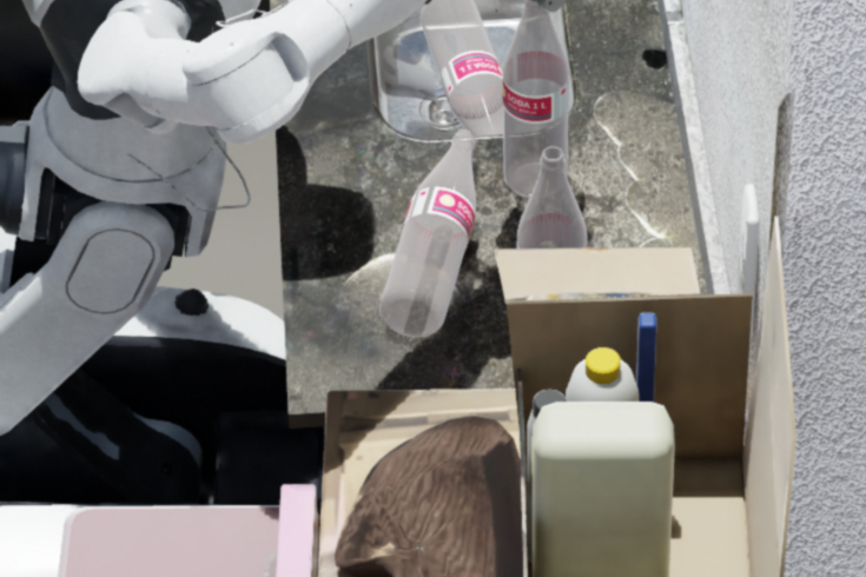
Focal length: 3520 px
the soda bottle @ (454, 196) width:
0.08 m
